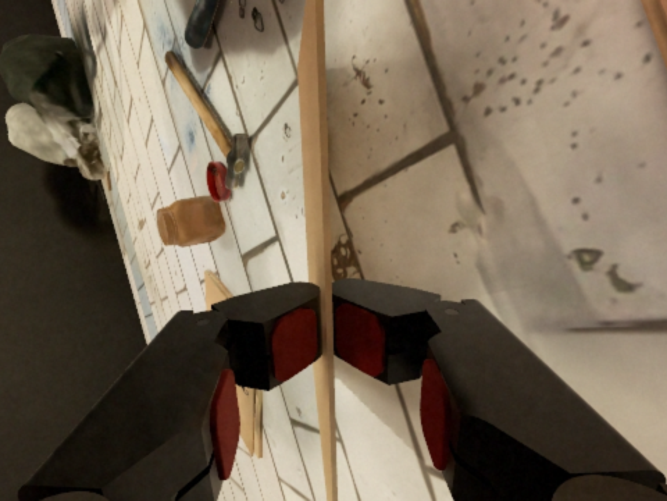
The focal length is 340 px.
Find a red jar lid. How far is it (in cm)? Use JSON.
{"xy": [216, 189], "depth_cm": 57.4}
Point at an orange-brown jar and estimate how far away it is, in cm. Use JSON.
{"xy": [207, 220], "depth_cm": 55.8}
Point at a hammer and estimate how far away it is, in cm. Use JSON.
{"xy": [196, 100], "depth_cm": 52.2}
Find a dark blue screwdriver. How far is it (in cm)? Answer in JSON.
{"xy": [202, 16], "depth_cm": 43.8}
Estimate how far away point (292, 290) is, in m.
0.187
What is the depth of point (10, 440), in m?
1.469
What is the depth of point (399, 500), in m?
0.361
